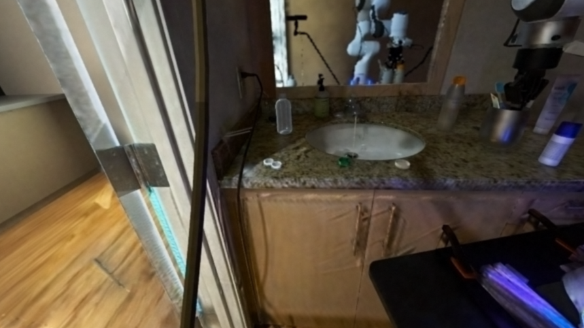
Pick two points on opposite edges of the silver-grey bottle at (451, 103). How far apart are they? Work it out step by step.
True span ≈ 17.0 cm
Edges: (442, 130), (458, 84)
Span in pixels = √((458 - 442)² + (130 - 84)²) = 49 px
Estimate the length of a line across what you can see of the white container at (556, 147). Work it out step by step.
True span ≈ 8.0 cm
Edges: (545, 164), (563, 137)
Span in pixels = √((563 - 545)² + (164 - 137)²) = 32 px
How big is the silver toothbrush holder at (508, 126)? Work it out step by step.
True span ≈ 12.6 cm
Edges: (496, 147), (510, 106)
Span in pixels = √((510 - 496)² + (147 - 106)²) = 43 px
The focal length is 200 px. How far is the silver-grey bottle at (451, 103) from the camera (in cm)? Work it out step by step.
Distance = focal length × true span / span in pixels = 200 × 17.0 / 49 = 69.4 cm
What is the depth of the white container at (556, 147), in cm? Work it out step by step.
Distance = focal length × true span / span in pixels = 200 × 8.0 / 32 = 50.0 cm
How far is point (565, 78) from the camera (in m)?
0.637
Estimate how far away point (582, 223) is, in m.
0.495
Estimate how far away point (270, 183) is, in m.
0.544
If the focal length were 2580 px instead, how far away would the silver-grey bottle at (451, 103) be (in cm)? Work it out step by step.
Distance = focal length × true span / span in pixels = 2580 × 17.0 / 49 = 895.1 cm
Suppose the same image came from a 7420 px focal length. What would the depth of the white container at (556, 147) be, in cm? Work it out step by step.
Distance = focal length × true span / span in pixels = 7420 × 8.0 / 32 = 1855.0 cm
